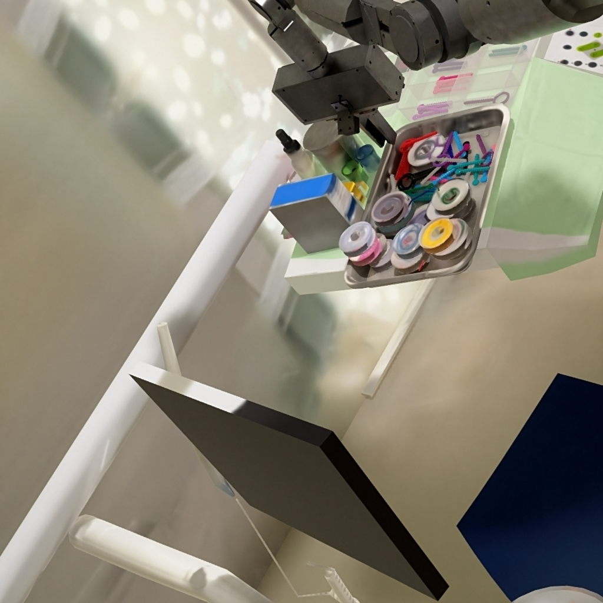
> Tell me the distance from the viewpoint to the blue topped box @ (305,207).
Around 1.97 meters.
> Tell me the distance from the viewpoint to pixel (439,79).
Around 2.13 meters.
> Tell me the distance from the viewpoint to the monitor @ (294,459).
Around 1.52 meters.
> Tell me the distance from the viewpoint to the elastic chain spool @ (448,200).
Around 1.89 meters.
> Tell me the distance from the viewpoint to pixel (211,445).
Around 1.75 meters.
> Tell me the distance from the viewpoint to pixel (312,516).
Around 1.67 meters.
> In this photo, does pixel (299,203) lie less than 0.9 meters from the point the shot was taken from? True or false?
False.
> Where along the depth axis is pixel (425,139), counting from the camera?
Around 2.05 meters.
